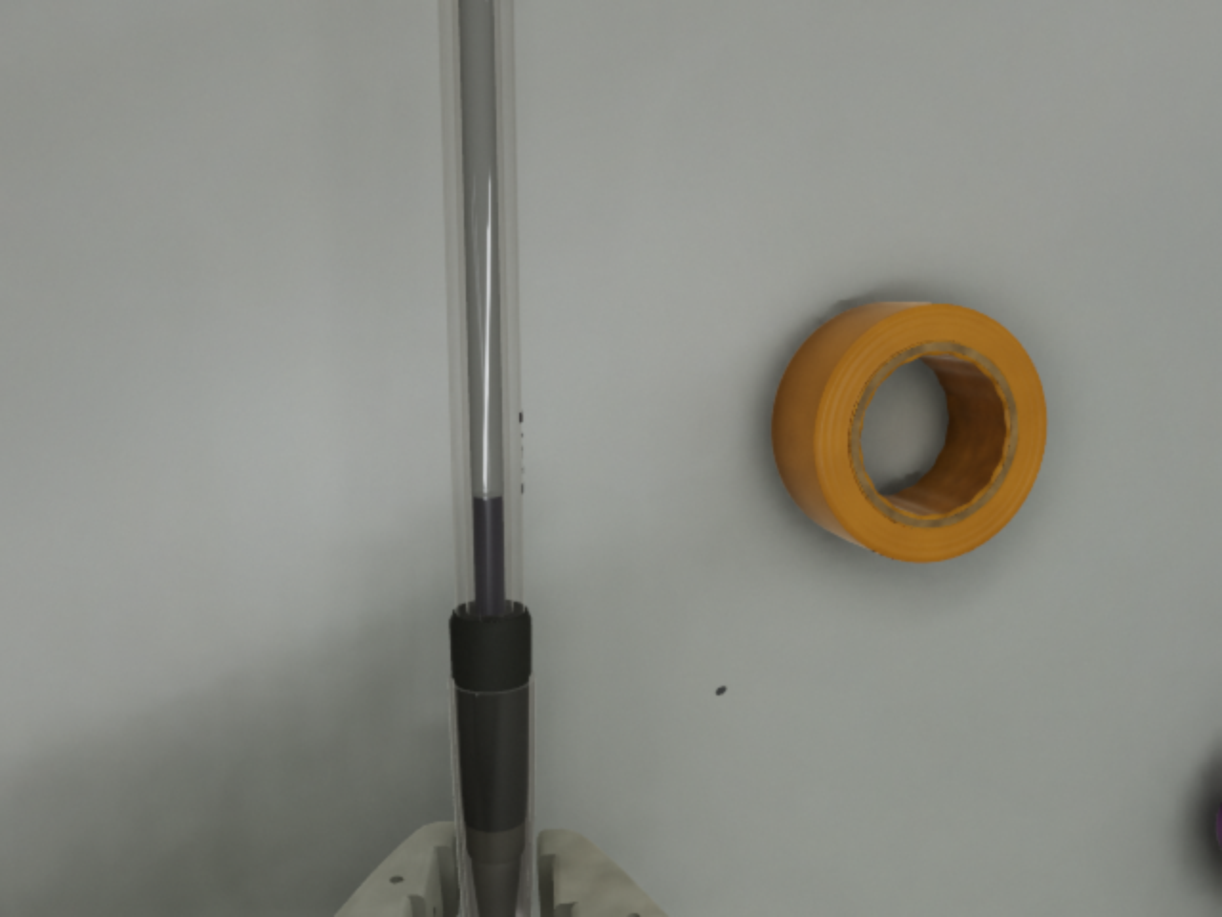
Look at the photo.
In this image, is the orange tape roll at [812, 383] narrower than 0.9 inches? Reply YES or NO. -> NO.
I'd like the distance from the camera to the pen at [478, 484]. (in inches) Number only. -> 5.5
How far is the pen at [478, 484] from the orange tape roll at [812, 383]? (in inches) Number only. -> 2.7
